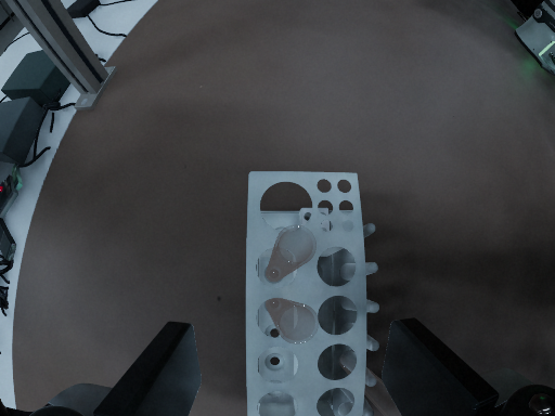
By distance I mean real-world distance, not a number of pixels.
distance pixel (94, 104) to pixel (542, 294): 72 cm
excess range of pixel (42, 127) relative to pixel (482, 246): 5 cm
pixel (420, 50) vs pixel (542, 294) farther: pixel (420, 50)
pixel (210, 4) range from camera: 36 cm
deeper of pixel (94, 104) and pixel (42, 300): pixel (94, 104)
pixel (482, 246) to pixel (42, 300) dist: 56 cm
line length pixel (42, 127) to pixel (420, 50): 66 cm
